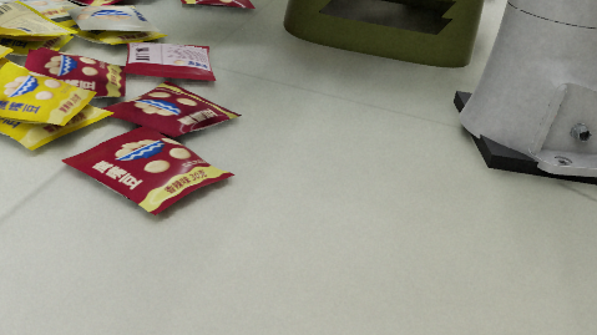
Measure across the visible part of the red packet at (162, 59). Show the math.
True span: about 9.8 cm
Edges: (127, 57), (209, 63)
Span in pixels = sqrt((209 - 127)^2 + (63 - 57)^2) = 82 px
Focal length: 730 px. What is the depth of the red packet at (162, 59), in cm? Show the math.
Depth = focal length * true span / span in pixels = 730 * 9.8 / 82 = 87.2 cm
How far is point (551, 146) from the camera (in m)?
0.735
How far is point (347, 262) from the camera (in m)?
0.553
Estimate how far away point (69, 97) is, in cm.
69.4
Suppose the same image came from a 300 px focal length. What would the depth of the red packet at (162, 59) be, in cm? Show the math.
Depth = focal length * true span / span in pixels = 300 * 9.8 / 82 = 35.9 cm
